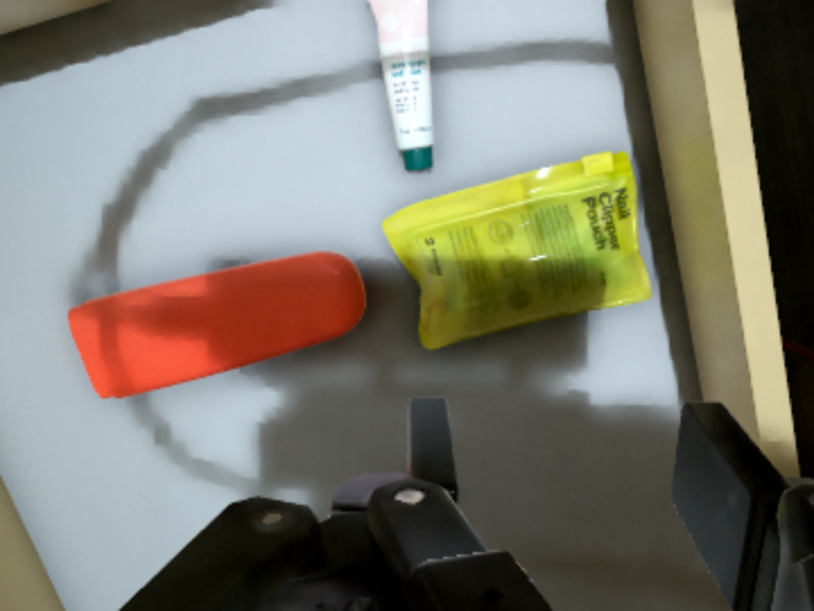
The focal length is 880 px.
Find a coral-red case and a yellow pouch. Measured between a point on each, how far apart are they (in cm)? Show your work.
Coral-red case: at (145, 342), depth: about 35.8 cm
Yellow pouch: at (498, 256), depth: about 34.2 cm
Difference across the image: about 14.5 cm
Depth difference = 35.8 - 34.2 = 1.6 cm
Distance = sqrt(difference across the image^2 + depth difference^2) = sqrt(14.5^2 + 1.6^2) = 14.6 cm
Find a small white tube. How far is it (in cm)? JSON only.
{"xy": [412, 130], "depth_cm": 33.3}
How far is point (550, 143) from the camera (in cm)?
34.8
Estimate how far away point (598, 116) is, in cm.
34.4
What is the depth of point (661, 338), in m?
0.375
